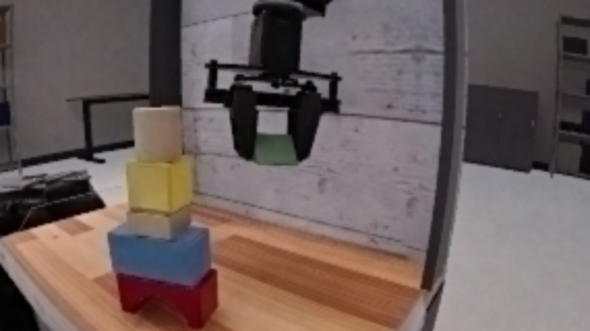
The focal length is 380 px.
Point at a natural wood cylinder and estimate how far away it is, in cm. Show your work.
Position in the image: (156, 131)
Endpoints: (157, 108), (157, 162)
Span in pixels = 162 - 108 = 54 px
Real span ≈ 3.0 cm
Depth = focal length × real span / span in pixels = 380 × 3.0 / 54 = 21.1 cm
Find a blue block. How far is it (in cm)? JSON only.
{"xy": [137, 259], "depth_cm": 21.9}
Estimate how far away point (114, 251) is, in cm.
22.3
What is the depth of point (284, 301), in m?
0.253
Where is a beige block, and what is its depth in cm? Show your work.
Position in the image: (137, 222)
Endpoints: (128, 226), (192, 220)
Span in pixels = √((192 - 128)² + (226 - 220)²) = 64 px
Real span ≈ 3.9 cm
Depth = focal length × real span / span in pixels = 380 × 3.9 / 64 = 23.2 cm
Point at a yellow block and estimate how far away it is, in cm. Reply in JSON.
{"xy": [164, 178], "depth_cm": 20.2}
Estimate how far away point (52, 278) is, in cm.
27.7
